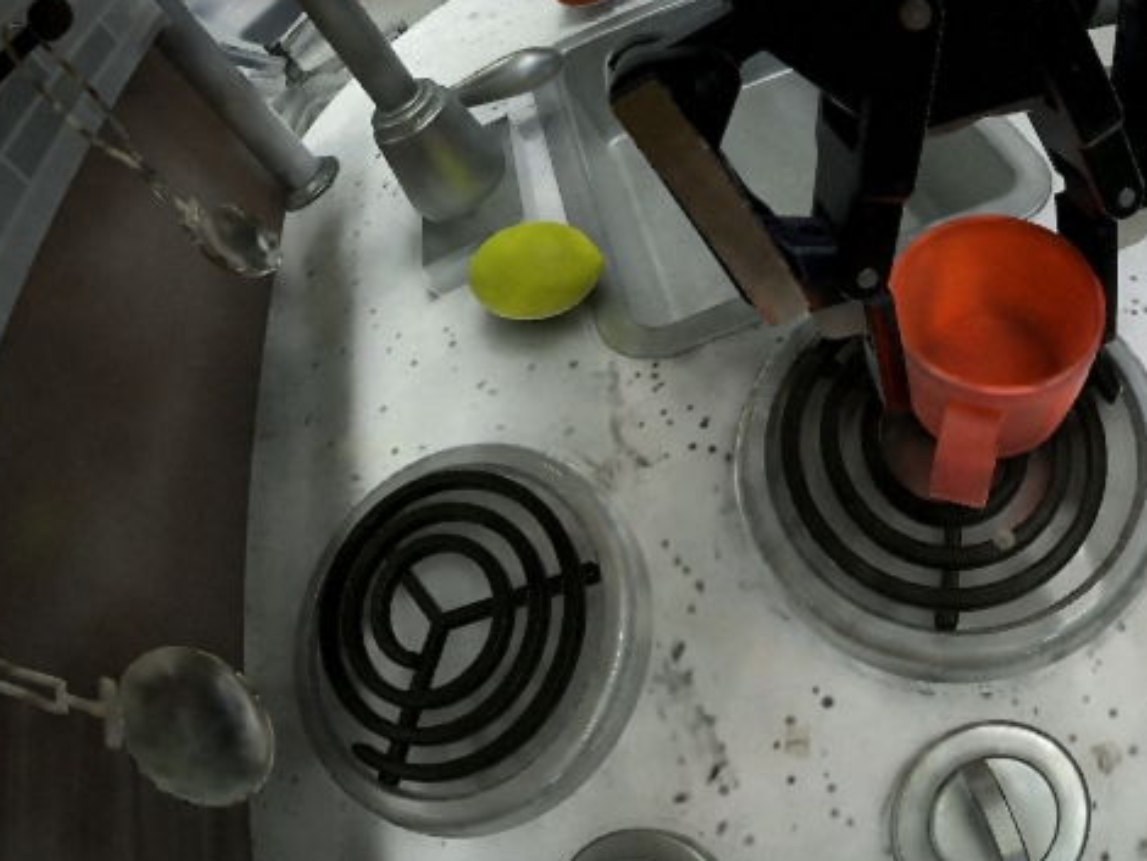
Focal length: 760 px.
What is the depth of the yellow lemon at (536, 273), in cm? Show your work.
True size ≈ 3.6 cm
Endpoints: (536, 221), (536, 318)
Size in the image = 318 - 221 = 97 px
Distance from the camera = focal length · true size / size in the image = 760 · 3.6 / 97 = 28.2 cm
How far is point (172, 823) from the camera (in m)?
0.202
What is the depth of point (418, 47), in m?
0.464
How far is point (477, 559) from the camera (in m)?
0.231
